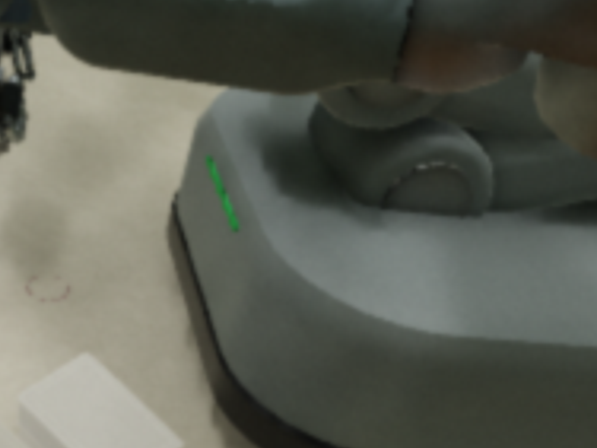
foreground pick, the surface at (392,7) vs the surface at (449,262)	surface at (392,7)
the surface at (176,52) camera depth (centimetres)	48
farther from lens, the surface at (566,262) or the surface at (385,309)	surface at (566,262)
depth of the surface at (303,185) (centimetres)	106
